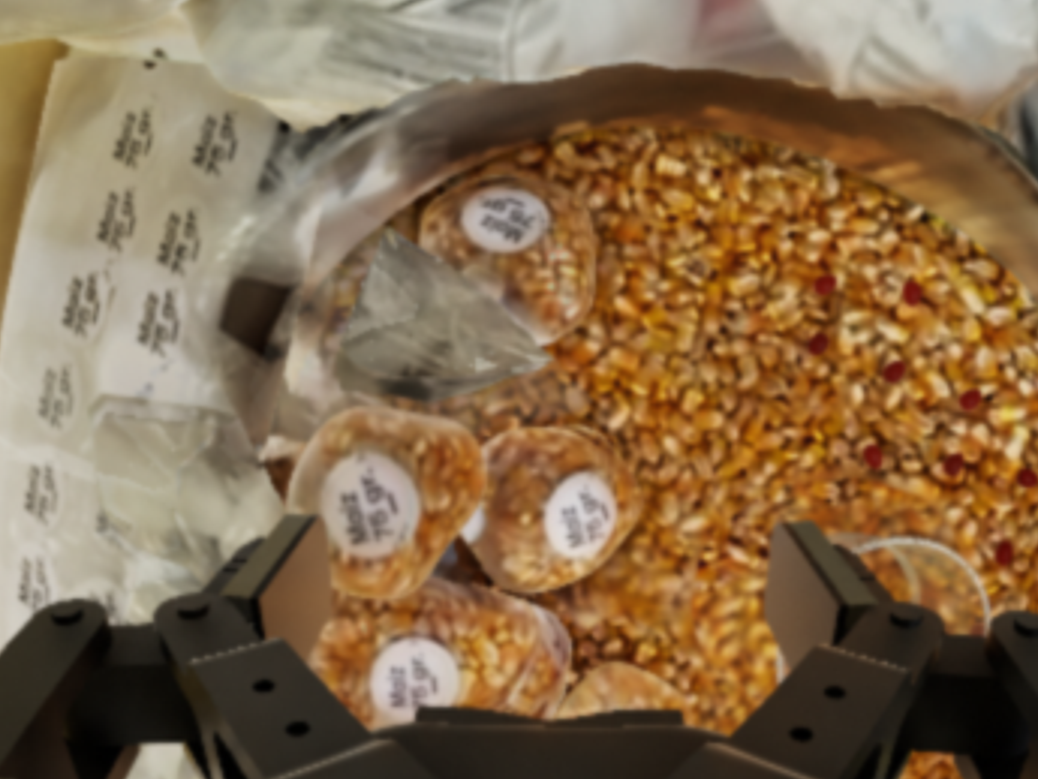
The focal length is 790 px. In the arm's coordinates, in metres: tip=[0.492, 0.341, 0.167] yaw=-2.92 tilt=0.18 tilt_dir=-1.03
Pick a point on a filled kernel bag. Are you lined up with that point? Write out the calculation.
Filled kernel bag: pixel (338, 332)
Spot straight below the gripper: (569, 460)
Error right in the picture: about -0.073 m
Error up in the picture: about 0.045 m
Picture right, in the arm's axes = (cos(yaw), sin(yaw)) = (cos(-2.92), sin(-2.92)) = (-0.976, -0.220)
Picture up, in the arm's axes = (-sin(yaw), cos(yaw)) = (0.220, -0.976)
Move = error right * picture right + error up * picture up = -0.073 * (-0.976, -0.220) + 0.045 * (0.220, -0.976) = (0.081, -0.028) m
Goal = tip + move = (0.492, 0.341) + (0.081, -0.028) = (0.573, 0.313) m
Distance to move = sqrt(0.081^2 + (-0.028)^2) = 0.086 m
Lined up (within 0.02 m)? 0.086 >= 0.02, so no
